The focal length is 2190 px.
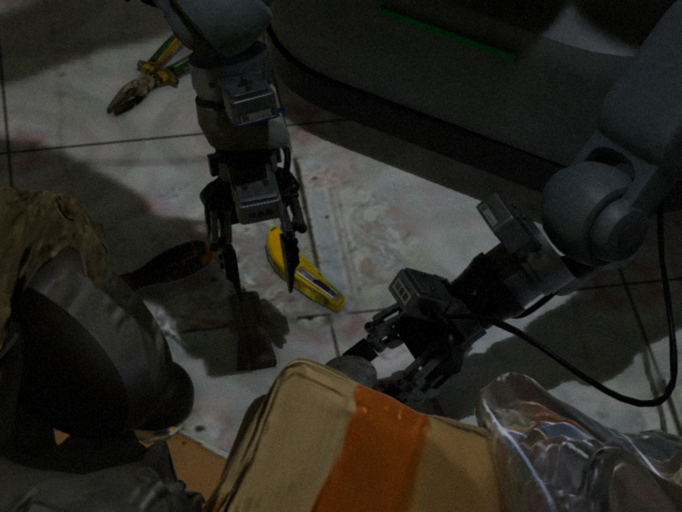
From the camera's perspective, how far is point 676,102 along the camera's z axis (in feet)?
6.569

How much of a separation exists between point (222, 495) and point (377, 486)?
10.5 cm

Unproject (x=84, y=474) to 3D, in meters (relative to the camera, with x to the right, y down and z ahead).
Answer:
(-0.223, 0.190, 1.906)

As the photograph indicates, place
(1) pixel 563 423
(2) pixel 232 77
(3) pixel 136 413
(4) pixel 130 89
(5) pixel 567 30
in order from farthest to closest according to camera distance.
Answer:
(4) pixel 130 89, (5) pixel 567 30, (2) pixel 232 77, (3) pixel 136 413, (1) pixel 563 423

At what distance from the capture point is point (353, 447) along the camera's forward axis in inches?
57.28

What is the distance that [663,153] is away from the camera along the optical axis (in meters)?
2.002

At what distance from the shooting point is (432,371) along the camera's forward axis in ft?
6.739

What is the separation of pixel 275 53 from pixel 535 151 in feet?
1.100

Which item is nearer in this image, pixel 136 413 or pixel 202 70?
pixel 136 413

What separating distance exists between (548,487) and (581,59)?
883 millimetres

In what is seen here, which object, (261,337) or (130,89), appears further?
(130,89)

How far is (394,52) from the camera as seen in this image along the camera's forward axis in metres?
2.281

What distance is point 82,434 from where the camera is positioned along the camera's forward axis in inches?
75.93

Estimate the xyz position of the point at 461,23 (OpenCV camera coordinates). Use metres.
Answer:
(0.122, -0.235, 2.212)

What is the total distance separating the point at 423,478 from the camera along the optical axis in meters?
1.454

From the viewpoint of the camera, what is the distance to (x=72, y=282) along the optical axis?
181.4 centimetres

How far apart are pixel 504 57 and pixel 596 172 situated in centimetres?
22.1

